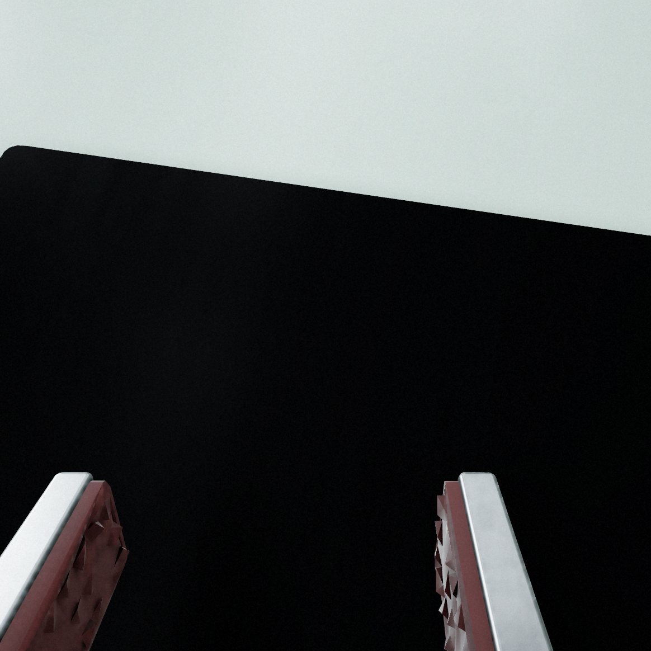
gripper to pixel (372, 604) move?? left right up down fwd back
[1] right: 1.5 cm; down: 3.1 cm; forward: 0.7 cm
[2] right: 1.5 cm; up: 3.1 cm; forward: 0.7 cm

1

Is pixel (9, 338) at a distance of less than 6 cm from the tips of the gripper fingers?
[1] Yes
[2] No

2

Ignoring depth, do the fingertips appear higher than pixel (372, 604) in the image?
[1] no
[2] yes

2

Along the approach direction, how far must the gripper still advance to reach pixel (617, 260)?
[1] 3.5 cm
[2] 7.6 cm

2

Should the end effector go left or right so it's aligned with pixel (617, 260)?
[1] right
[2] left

1

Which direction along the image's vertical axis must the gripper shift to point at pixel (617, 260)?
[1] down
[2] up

2

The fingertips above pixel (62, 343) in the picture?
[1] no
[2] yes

1

